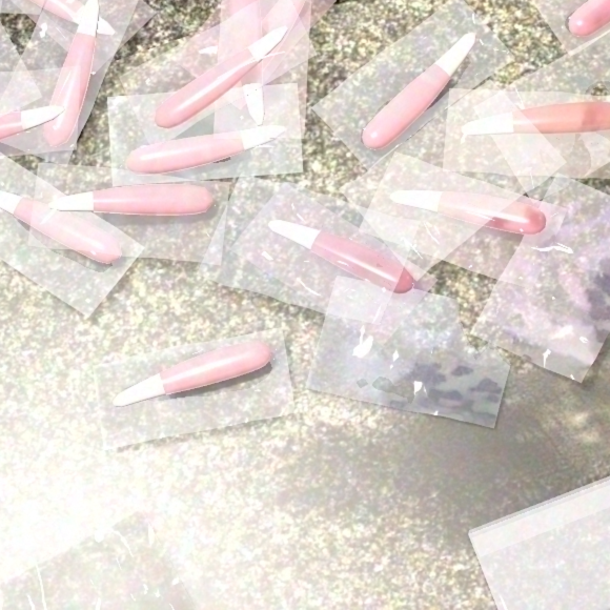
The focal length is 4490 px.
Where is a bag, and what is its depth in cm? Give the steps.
Location: (472, 168)
Edges: (378, 234), (522, 122)
Apparent span = √((522 - 378)² + (234 - 122)²) = 182 px
Real span ≈ 11.4 cm
Distance from the camera = focal length · real span / apparent span = 4490 · 11.4 / 182 = 281.2 cm
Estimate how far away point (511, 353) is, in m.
2.726
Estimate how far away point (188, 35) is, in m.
2.815
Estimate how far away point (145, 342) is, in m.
2.740
